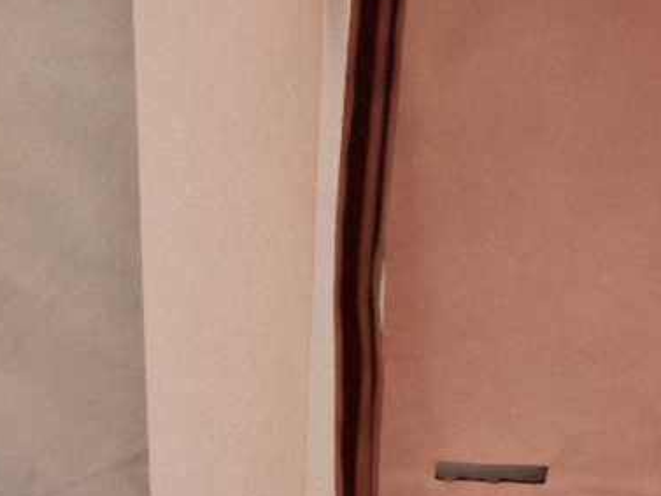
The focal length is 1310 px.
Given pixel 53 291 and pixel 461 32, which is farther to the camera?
pixel 53 291

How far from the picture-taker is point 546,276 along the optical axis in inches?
8.52

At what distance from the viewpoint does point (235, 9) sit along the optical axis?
93mm

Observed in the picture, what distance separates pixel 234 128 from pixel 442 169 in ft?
0.368

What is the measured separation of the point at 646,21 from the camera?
19.5 centimetres

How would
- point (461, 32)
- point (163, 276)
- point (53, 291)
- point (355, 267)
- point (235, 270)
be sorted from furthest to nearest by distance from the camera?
point (53, 291) > point (461, 32) > point (163, 276) > point (235, 270) > point (355, 267)

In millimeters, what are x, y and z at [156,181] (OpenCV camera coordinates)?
(-21, -8, 157)

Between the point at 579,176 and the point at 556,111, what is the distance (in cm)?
1.2

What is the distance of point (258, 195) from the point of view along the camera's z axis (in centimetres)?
9.0

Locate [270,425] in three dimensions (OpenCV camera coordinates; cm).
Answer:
(-0.4, 1.3, 9.2)

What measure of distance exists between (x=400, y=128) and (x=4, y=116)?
0.063 m

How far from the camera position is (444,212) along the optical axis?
21.1 cm

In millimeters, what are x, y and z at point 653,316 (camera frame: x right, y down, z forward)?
(54, 11, 220)

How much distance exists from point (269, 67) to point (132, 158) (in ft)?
0.428

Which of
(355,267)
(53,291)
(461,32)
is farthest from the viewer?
(53,291)

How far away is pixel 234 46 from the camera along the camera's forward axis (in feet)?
0.312

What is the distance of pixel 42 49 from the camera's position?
0.660 feet

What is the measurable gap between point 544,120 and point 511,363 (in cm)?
4.5

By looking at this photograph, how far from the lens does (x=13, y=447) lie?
0.780ft

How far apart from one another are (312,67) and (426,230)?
0.472 feet

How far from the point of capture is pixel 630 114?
0.203 meters

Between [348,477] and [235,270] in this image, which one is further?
[235,270]
